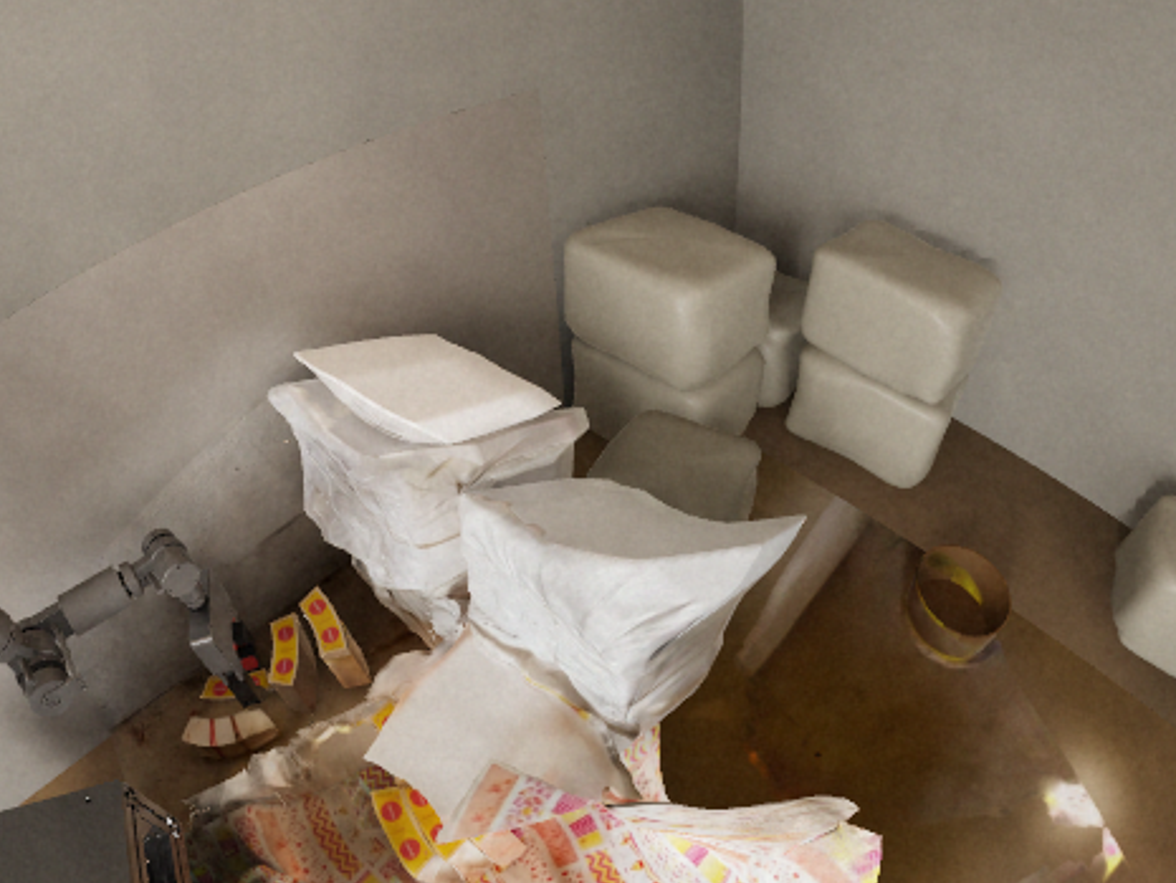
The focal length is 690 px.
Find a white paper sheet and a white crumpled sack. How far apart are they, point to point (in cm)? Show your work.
White paper sheet: pixel (519, 755), depth ≈ 103.3 cm
White crumpled sack: pixel (615, 562), depth ≈ 96.1 cm
Gap in the image plane ≈ 33.9 cm
Depth gap = 103.3 - 96.1 = 7.2 cm
Straight-line distance = √(gap in the image plane² + depth gap²) = √(33.9² + 7.2²) = 34.7 cm
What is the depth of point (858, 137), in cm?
150.6
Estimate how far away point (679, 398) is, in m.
1.496
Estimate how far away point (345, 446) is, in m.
1.010
